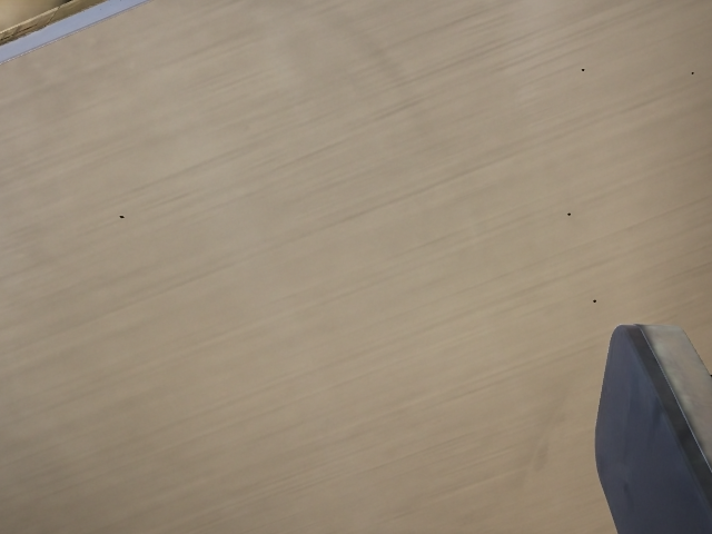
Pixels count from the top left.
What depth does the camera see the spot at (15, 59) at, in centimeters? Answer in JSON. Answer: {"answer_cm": 36.5}
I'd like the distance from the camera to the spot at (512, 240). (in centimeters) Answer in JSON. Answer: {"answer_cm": 42.6}
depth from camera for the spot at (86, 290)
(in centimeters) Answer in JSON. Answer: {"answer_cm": 41.1}
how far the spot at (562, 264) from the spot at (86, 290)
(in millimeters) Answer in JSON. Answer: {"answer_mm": 205}
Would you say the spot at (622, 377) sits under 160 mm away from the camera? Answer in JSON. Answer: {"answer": true}
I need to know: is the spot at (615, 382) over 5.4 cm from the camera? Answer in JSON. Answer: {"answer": true}
